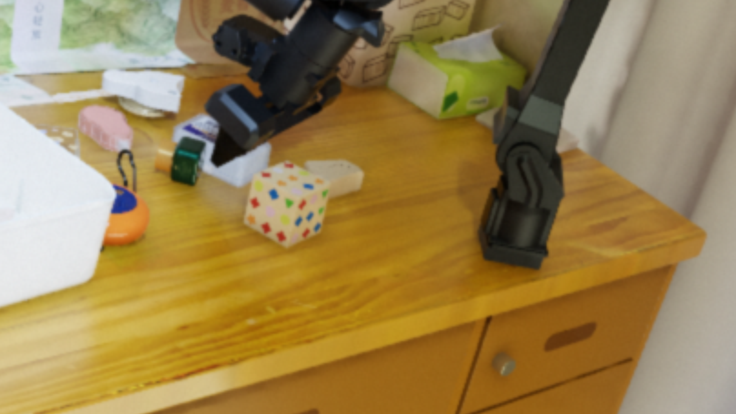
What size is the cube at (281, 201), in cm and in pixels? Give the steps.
Real size ≈ 8.1 cm
Endpoints: (251, 186), (322, 222)
Size in the image = √((322 − 251)² + (222 − 186)²) = 80 px
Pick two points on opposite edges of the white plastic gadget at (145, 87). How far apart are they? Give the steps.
Real size ≈ 8.4 cm
Endpoints: (102, 80), (180, 94)
Size in the image = √((180 − 102)² + (94 − 80)²) = 79 px
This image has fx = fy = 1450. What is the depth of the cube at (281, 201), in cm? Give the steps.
Distance = focal length × real size ÷ size in the image = 1450 × 8.1 ÷ 80 = 146.8 cm
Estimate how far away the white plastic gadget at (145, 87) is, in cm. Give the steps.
Distance = focal length × real size ÷ size in the image = 1450 × 8.4 ÷ 79 = 154.2 cm
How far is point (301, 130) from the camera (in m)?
1.650
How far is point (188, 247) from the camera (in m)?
1.375
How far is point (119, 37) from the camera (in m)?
1.690
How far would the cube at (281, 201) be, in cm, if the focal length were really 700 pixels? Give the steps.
Distance = focal length × real size ÷ size in the image = 700 × 8.1 ÷ 80 = 70.9 cm
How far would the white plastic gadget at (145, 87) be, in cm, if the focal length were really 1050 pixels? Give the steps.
Distance = focal length × real size ÷ size in the image = 1050 × 8.4 ÷ 79 = 111.6 cm
